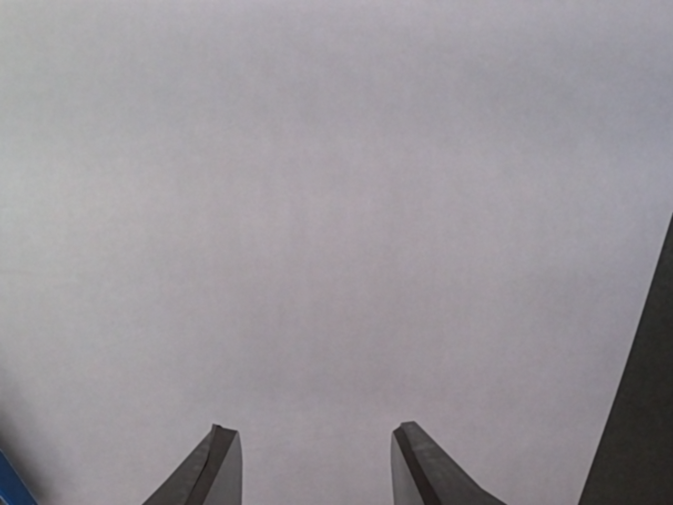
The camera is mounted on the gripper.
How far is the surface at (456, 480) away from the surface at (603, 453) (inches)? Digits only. 44.3
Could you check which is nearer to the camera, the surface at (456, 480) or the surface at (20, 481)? surface at (456, 480)
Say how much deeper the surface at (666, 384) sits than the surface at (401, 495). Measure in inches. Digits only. 37.9
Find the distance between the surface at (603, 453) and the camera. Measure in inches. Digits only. 44.6
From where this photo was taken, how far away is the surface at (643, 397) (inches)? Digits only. 43.3
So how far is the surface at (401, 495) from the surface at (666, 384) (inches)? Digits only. 42.5
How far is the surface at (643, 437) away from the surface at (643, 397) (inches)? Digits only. 2.8
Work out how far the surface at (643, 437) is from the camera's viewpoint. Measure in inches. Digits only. 44.3
